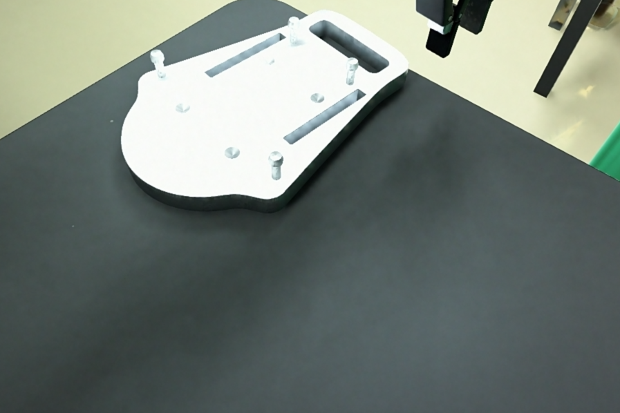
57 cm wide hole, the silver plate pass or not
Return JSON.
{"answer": true}
